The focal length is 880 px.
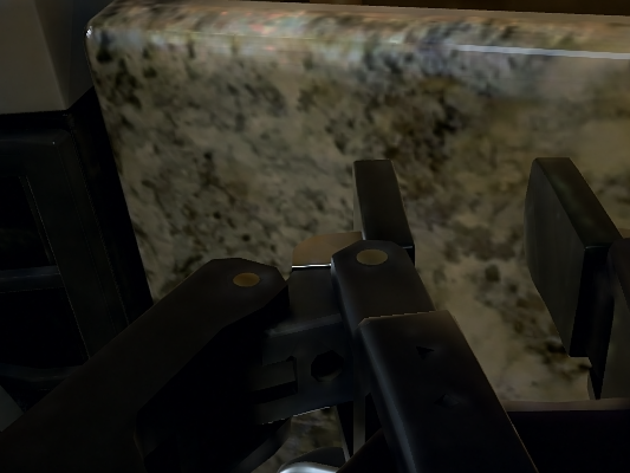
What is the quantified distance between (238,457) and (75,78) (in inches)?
9.89

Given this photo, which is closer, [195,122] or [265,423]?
[265,423]

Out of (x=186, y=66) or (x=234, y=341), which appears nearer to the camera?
(x=234, y=341)

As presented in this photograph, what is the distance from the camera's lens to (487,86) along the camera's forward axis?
0.292 meters

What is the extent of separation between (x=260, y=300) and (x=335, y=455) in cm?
28.6

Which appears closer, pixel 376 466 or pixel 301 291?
pixel 376 466

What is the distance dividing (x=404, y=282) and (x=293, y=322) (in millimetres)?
16

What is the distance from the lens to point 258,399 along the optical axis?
12.6cm

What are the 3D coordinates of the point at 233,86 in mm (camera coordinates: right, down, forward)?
(-30, -54, 322)

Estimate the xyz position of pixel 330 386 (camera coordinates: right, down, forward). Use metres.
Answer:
(0.002, 0.022, 0.128)

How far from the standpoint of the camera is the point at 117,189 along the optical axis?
16.21 inches

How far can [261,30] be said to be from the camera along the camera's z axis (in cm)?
31.2

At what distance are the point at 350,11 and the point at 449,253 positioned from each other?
0.098 metres

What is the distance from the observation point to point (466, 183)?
0.316 meters

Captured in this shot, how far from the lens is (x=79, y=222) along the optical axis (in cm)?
35.7

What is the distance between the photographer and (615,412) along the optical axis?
101mm

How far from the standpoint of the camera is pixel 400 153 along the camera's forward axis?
0.317 m

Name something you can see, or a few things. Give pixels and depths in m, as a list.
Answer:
- stove grate (69, 232): 0.362 m
